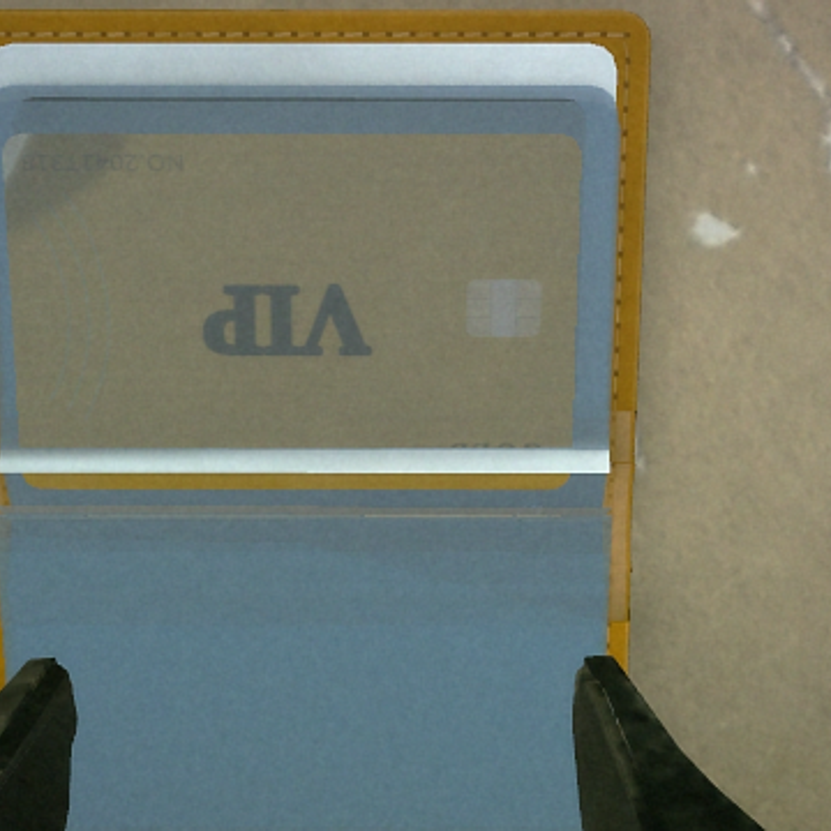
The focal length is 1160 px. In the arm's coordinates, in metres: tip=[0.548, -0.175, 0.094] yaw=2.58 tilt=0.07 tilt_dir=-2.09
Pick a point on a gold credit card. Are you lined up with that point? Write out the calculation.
Gold credit card: pixel (365, 483)
Where the gripper would land: (331, 682)
Gap right in the picture ≈ 0.005 m
Gap up in the picture ≈ 0.031 m
Picture right, in the arm's axes = (cos(yaw), sin(yaw)) = (cos(2.58), sin(2.58)) = (-0.846, 0.533)
Picture up, in the arm's axes = (-sin(yaw), cos(yaw)) = (-0.533, -0.846)
Move = gap right × picture right + gap up × picture up = 0.005 × (-0.846, 0.533) + 0.031 × (-0.533, -0.846) = (-0.021, -0.024) m
Target = tip + move = (0.548, -0.175) + (-0.021, -0.024) = (0.527, -0.199) m
Distance to move = √((-0.021)² + (-0.024)²) = 0.032 m
Lined up (within 0.02 m)? 0.032 ≥ 0.02, so no
